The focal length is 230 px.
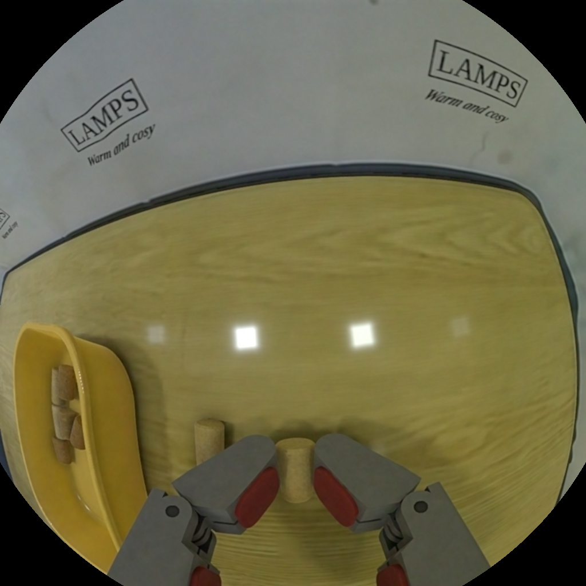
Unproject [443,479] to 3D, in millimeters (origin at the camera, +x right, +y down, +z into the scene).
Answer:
(114, 141, 109)

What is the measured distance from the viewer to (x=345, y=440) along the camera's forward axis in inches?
3.71

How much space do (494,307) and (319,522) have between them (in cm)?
21.6

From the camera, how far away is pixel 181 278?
0.176 meters

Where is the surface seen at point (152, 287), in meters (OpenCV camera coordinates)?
(-0.122, -0.005, 0.177)

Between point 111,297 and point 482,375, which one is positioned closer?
point 482,375

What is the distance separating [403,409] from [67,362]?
1.067 feet

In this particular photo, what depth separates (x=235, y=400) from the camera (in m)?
0.145

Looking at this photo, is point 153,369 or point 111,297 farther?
point 111,297

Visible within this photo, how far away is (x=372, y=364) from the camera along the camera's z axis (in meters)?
0.143

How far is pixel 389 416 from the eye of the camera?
13.1 cm

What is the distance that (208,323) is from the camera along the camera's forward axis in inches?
6.41

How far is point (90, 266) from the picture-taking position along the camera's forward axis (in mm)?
197

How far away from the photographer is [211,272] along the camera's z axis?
0.174m

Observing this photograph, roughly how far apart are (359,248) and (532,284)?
0.185 metres

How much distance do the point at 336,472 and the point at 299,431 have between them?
6.4 cm

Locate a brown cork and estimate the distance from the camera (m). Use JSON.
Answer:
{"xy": [66, 392], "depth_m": 0.138}

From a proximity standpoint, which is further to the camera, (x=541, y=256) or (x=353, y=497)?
(x=541, y=256)
